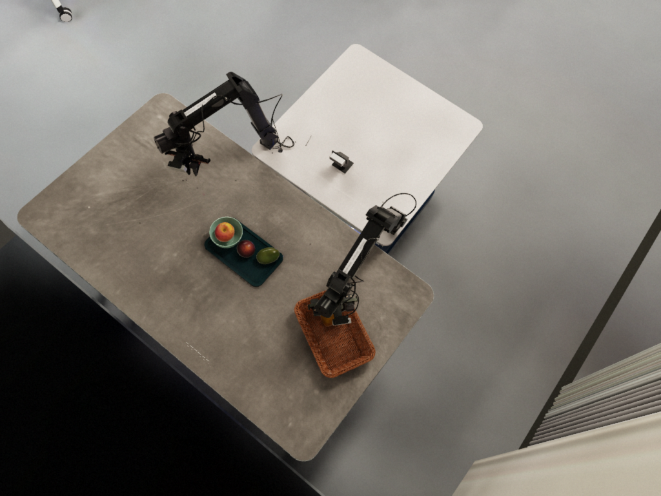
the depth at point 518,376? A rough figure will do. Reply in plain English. 2.9 m or so.
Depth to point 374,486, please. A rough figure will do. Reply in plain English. About 2.7 m.
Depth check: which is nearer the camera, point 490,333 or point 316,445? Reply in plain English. It's point 316,445.
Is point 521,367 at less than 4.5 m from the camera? yes
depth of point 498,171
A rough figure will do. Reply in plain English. It's 3.4 m away.
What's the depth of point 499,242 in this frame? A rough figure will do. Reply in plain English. 3.2 m.
